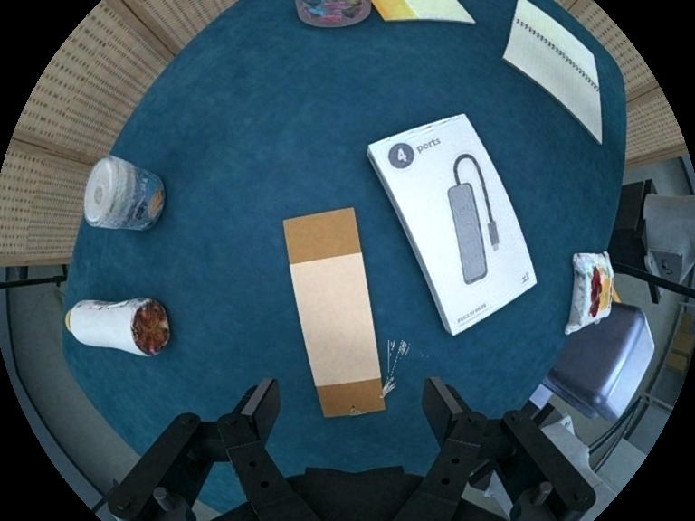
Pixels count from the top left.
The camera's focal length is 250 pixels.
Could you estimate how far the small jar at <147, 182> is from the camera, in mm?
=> About 192 mm
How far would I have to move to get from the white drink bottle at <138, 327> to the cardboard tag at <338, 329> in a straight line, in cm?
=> About 20.7 cm
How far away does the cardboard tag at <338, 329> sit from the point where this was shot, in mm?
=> About 229 mm
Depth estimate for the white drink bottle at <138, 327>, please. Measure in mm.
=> About 179 mm
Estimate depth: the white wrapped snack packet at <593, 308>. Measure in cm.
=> About 19.9 cm
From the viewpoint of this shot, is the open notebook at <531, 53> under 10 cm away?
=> No
